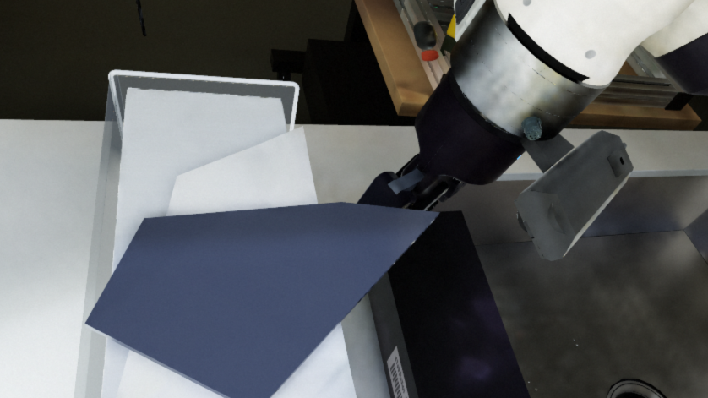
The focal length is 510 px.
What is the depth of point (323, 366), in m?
0.231
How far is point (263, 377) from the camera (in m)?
0.218
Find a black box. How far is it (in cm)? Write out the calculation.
Position in the image: (434, 323)
Edges: (379, 346), (500, 317)
Apparent span = √((500 - 379)² + (346 - 317)²) = 124 px
Real span ≈ 10.2 cm
Depth = focal length · real span / apparent span = 510 · 10.2 / 124 = 42.0 cm
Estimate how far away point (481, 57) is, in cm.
29.1
